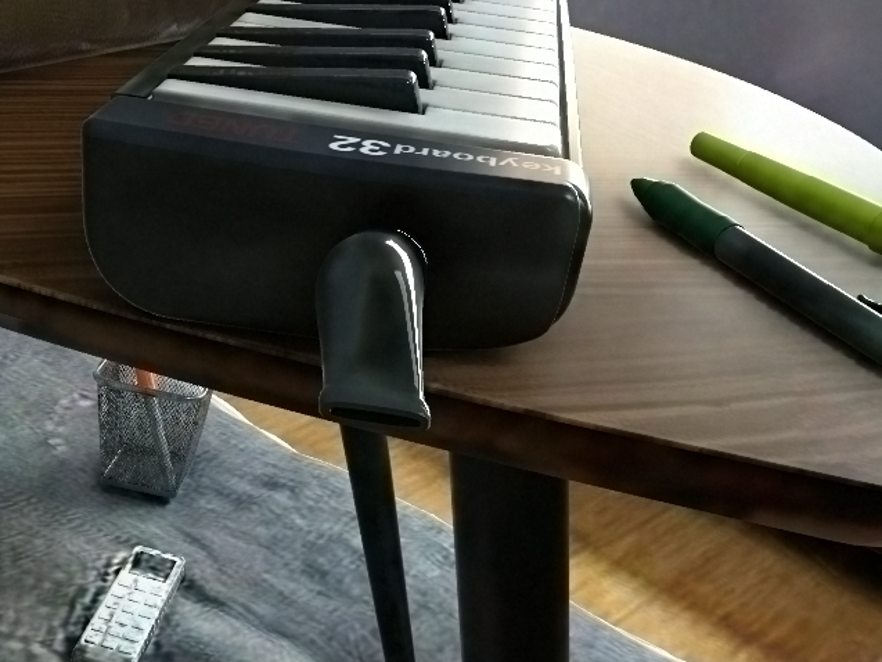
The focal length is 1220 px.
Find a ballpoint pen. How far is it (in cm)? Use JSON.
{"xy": [683, 216], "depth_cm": 31.7}
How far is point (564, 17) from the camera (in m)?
0.410
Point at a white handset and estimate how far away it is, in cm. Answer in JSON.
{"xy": [164, 572], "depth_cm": 95.4}
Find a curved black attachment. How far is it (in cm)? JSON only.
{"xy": [385, 302], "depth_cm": 18.7}
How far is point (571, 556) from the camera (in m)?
1.843
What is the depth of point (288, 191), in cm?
23.2
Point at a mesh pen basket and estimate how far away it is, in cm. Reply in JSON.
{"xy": [115, 470], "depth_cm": 111.2}
